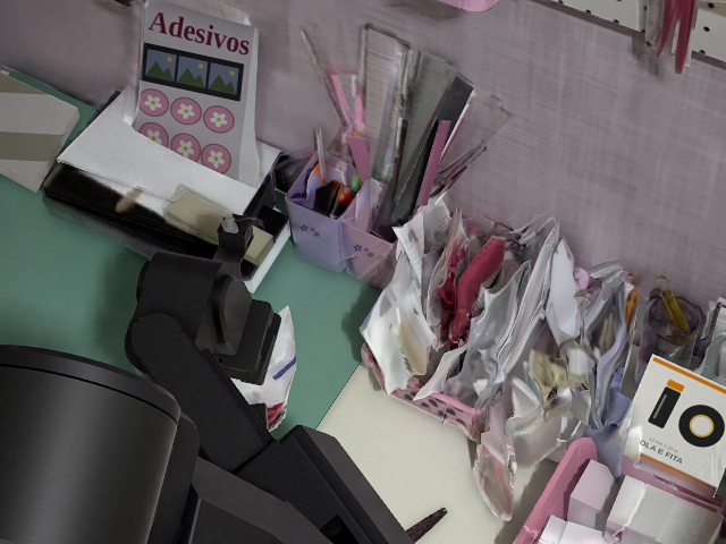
| the white sheets seen at (180,175) camera range (centimeters) | 169 |
| farther one between the spot at (599,391) and the lilac pen cup seen at (312,239) | lilac pen cup seen at (312,239) |
| Distance (the spot at (562,281), the spot at (141,331)) (centimeters) | 47 |
| closer to camera (the packet seen at (520,444) vs the spot at (141,331)) | spot at (141,331) |
| the printed sheet seen at (208,53) camera depth (centimeters) | 162 |
| point-to-point distance the white sheets seen at (180,175)–the packet seen at (520,444) (centimeters) | 49 |
